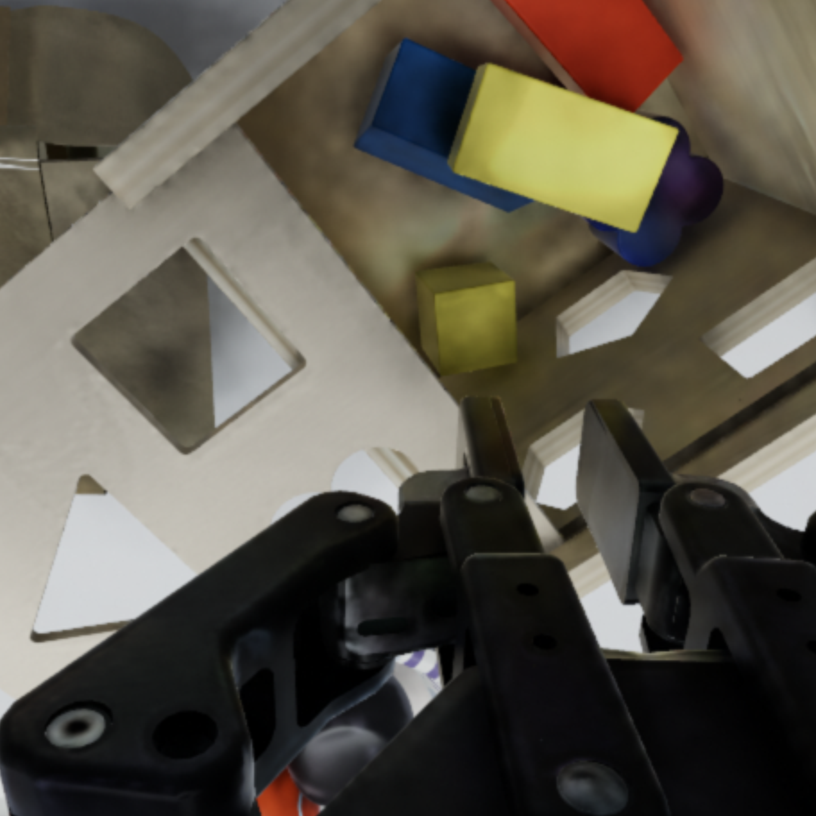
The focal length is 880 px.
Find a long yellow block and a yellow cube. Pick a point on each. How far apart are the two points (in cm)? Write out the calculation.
Long yellow block: pixel (518, 142), depth ≈ 23.6 cm
Yellow cube: pixel (464, 326), depth ≈ 28.7 cm
Offset in the image plane ≈ 4.3 cm
Depth offset = 28.7 - 23.6 = 5.1 cm
Straight-line distance = √(offset in the image plane² + depth offset²) = √(4.3² + 5.1²) = 6.7 cm
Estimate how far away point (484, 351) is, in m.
0.29
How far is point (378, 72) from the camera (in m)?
0.28
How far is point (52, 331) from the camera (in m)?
0.18
